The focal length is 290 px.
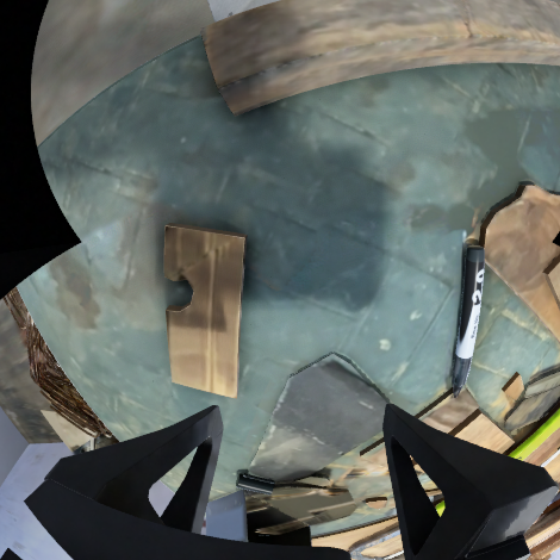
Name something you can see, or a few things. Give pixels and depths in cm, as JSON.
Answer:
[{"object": "black white marker pen", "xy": [467, 312], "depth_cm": 15.1}, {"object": "narrow grey brown wooden board", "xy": [299, 44], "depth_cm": 10.1}]

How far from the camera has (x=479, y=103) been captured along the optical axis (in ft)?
0.396

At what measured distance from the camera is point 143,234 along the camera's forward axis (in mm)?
159

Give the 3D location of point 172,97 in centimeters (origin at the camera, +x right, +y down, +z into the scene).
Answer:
(-6.3, -10.1, 13.4)

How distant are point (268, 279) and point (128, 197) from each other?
0.321ft

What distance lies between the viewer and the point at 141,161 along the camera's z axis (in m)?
0.146

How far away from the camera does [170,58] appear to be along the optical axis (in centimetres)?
12.6

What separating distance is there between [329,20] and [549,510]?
0.721m

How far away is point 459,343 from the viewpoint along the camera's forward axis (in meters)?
0.162

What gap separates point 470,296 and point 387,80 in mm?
134

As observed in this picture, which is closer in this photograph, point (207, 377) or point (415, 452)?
point (415, 452)

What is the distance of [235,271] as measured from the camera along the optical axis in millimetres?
156

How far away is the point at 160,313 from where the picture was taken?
17.5 centimetres

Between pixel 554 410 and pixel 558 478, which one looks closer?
pixel 554 410

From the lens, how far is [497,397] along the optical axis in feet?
0.609

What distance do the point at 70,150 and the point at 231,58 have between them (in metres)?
0.121

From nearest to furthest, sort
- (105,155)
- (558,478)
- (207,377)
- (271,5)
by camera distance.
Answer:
(271,5), (105,155), (207,377), (558,478)

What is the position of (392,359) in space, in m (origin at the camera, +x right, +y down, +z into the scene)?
(0.073, 0.052, 0.176)
